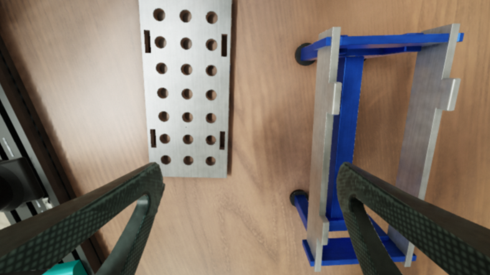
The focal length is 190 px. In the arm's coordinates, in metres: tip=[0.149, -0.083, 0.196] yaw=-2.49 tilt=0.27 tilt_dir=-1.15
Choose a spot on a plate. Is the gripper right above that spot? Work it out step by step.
Plate: pixel (148, 11)
Where the gripper would land: (242, 121)
Gap right in the picture ≈ -0.084 m
Gap up in the picture ≈ 0.107 m
Picture right, in the arm's axes = (cos(yaw), sin(yaw)) = (cos(-2.49), sin(-2.49)) = (-0.795, -0.606)
Picture up, in the arm's axes = (-sin(yaw), cos(yaw)) = (0.606, -0.795)
Move = gap right × picture right + gap up × picture up = -0.084 × (-0.795, -0.606) + 0.107 × (0.606, -0.795) = (0.132, -0.034) m
Goal = tip + move = (0.149, -0.083) + (0.132, -0.034) = (0.281, -0.117) m
Distance to move = √(0.132² + (-0.034)²) = 0.136 m
Lined up (within 0.02 m)? 0.136 ≥ 0.02, so no
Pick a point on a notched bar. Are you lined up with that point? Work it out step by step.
Notched bar: pixel (433, 88)
Where the gripper would land: (242, 121)
Gap right in the picture ≈ 0.125 m
Gap up in the picture ≈ 0.038 m
Picture right, in the arm's axes = (cos(yaw), sin(yaw)) = (cos(-2.49), sin(-2.49)) = (-0.795, -0.606)
Picture up, in the arm's axes = (-sin(yaw), cos(yaw)) = (0.606, -0.795)
Move = gap right × picture right + gap up × picture up = 0.125 × (-0.795, -0.606) + 0.038 × (0.606, -0.795) = (-0.076, -0.106) m
Goal = tip + move = (0.149, -0.083) + (-0.076, -0.106) = (0.073, -0.189) m
Distance to move = √((-0.076)² + (-0.106)²) = 0.130 m
Lined up (within 0.02 m)? 0.130 ≥ 0.02, so no
